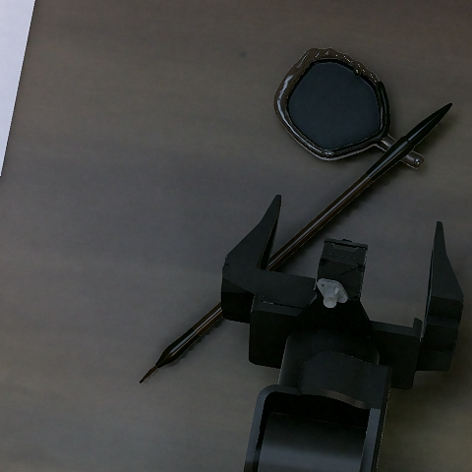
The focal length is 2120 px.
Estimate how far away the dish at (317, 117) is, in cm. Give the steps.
True size ≈ 7.4 cm
Edge pixels: (275, 113), (386, 92)
Apparent size = √((386 - 275)² + (113 - 92)²) = 113 px
Depth = focal length × true size / apparent size = 2120 × 7.4 / 113 = 138.8 cm
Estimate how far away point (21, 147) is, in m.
1.406
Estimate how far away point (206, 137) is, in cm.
140.7
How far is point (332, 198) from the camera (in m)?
1.398
